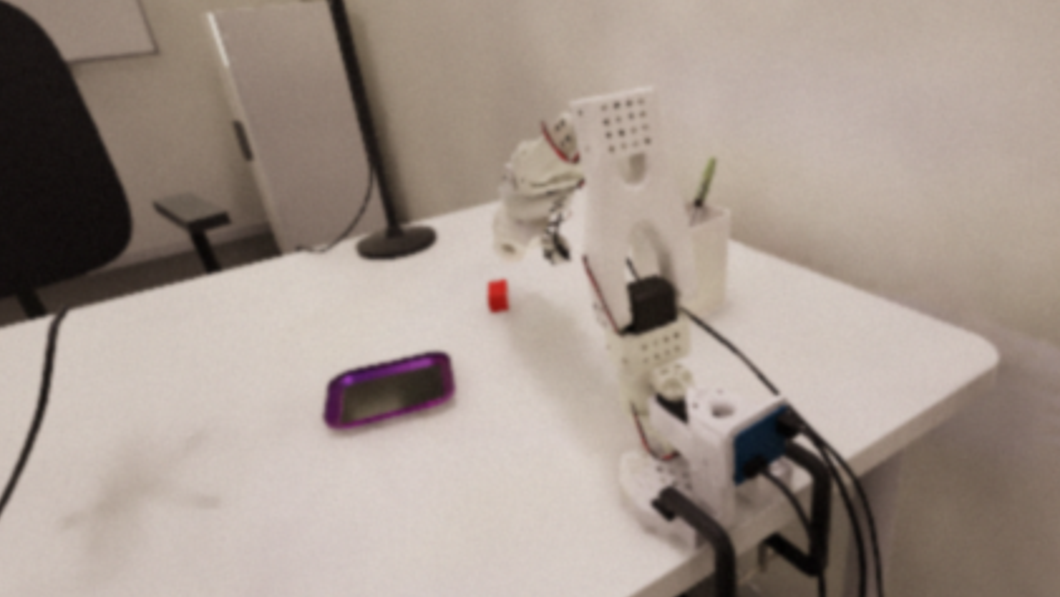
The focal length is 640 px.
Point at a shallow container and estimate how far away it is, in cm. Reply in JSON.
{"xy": [368, 399], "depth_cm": 55.1}
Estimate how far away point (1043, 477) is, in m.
0.60
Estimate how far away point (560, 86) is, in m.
1.17
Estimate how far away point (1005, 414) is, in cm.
61.5
